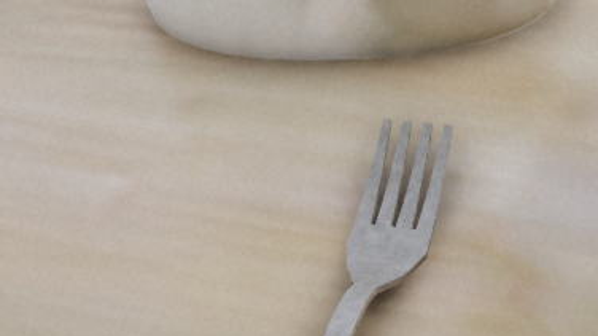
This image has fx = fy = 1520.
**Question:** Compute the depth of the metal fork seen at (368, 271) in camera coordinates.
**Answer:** 441 millimetres

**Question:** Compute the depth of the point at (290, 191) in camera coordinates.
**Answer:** 478 millimetres

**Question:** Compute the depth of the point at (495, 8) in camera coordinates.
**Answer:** 518 millimetres

